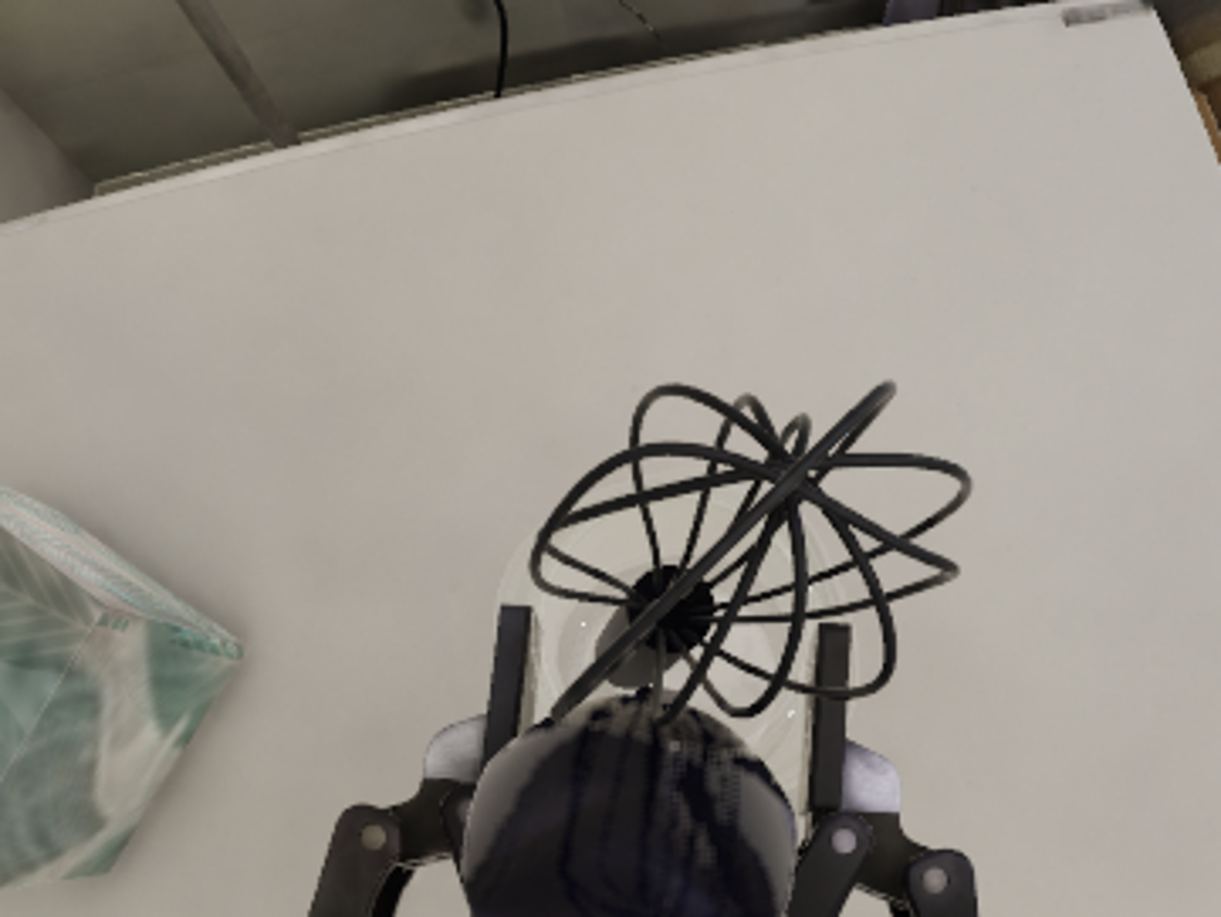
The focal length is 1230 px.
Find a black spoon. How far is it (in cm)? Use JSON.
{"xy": [607, 854], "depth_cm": 15.9}
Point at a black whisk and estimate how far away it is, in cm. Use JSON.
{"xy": [688, 600], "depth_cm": 27.9}
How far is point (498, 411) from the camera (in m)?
0.491
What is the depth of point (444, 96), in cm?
121.9
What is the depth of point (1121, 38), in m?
0.500
